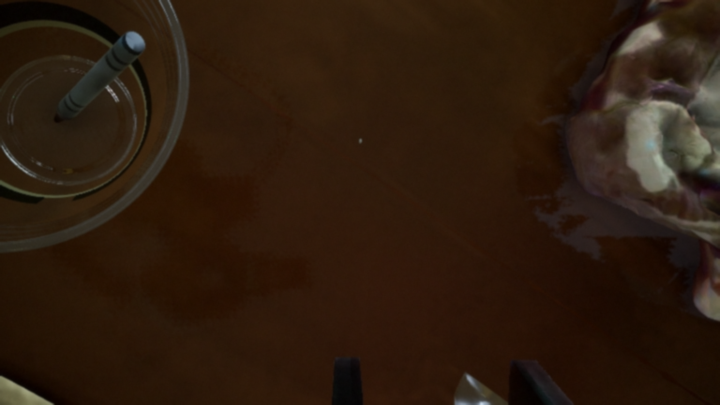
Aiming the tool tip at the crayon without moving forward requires 11.7 cm to the left and 9.1 cm up.
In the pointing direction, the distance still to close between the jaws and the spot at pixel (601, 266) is 17.4 cm.
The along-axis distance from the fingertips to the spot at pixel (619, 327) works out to 17.2 cm.
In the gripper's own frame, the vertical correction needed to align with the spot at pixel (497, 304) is 2.6 cm down.
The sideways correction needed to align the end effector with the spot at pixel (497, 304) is 6.2 cm to the right.
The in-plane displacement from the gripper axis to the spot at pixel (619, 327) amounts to 14.4 cm to the right and 4.9 cm down.
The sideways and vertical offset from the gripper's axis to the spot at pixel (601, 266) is 13.1 cm to the right and 1.1 cm down.
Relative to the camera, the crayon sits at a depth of 21.1 cm.
